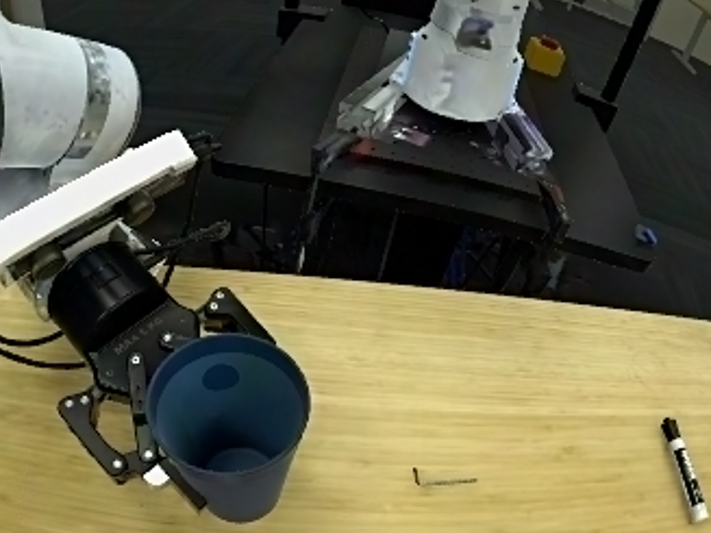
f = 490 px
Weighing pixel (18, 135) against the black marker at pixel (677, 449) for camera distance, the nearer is pixel (18, 135).
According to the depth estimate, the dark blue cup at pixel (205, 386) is 283mm from the camera.
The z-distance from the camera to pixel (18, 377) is 397mm.
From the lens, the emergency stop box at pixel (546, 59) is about 914mm away.
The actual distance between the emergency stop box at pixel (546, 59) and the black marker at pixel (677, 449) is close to 794mm.
